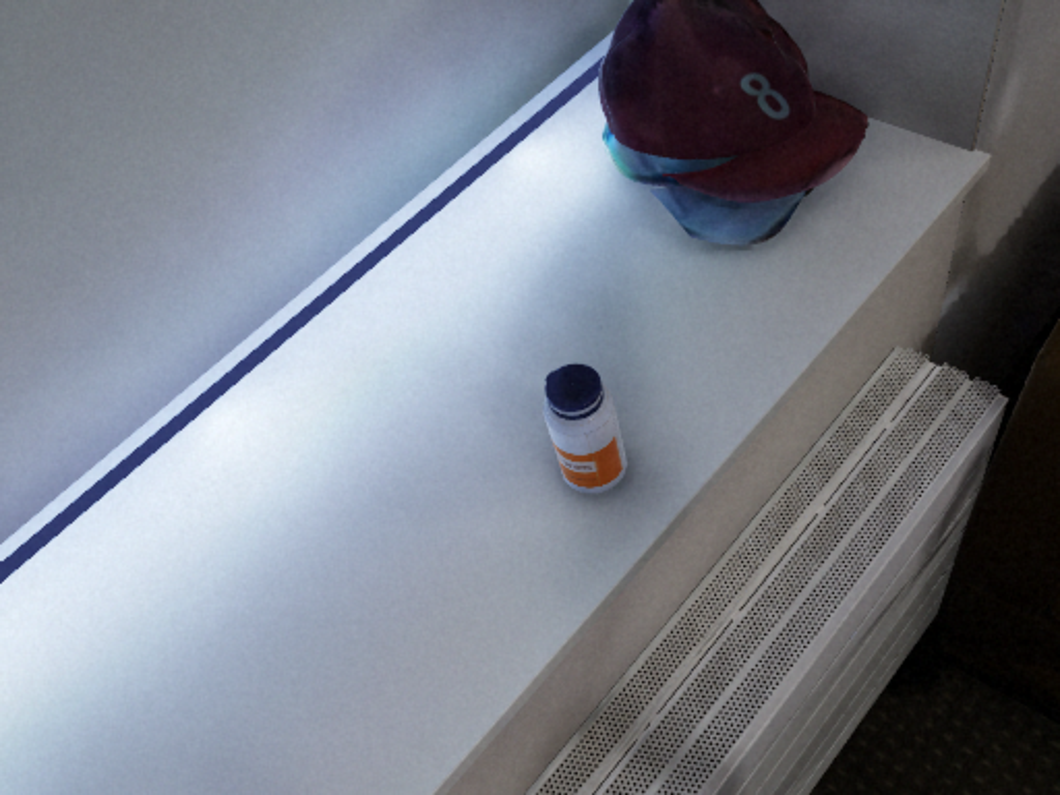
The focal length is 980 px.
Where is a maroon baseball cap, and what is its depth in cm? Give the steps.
Pixel: (700, 104)
Edges: (627, 10), (807, 190)
Apparent size = √((807 − 627)² + (190 − 10)²) = 255 px
Real size ≈ 21.8 cm
Depth = focal length × real size / apparent size = 980 × 21.8 / 255 = 83.8 cm
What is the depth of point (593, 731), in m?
0.81
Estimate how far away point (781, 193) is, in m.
0.83
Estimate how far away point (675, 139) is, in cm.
83.5
